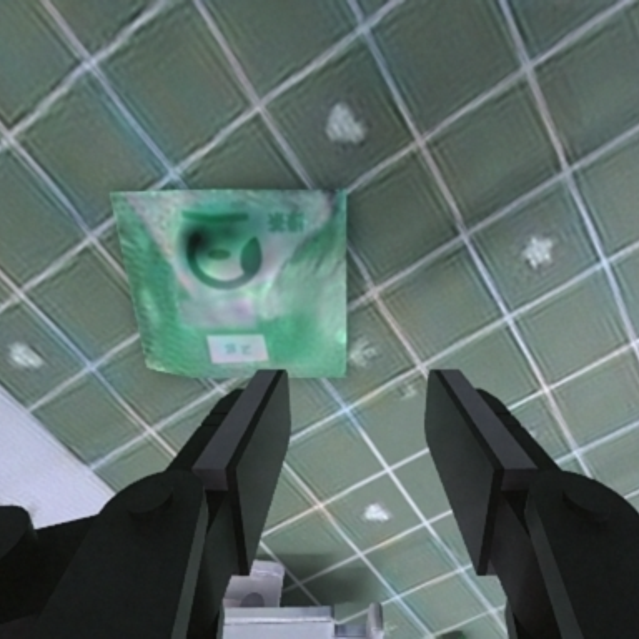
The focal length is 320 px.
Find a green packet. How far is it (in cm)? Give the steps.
Pixel: (240, 268)
Endpoints: (128, 283), (345, 283)
Apparent size = 345 - 128 = 217 px
Physical size ≈ 10.2 cm
Distance from the camera = focal length · physical size / apparent size = 320 · 10.2 / 217 = 15.0 cm
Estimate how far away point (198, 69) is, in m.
0.127
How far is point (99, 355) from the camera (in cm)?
16.3
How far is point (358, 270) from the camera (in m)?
0.151
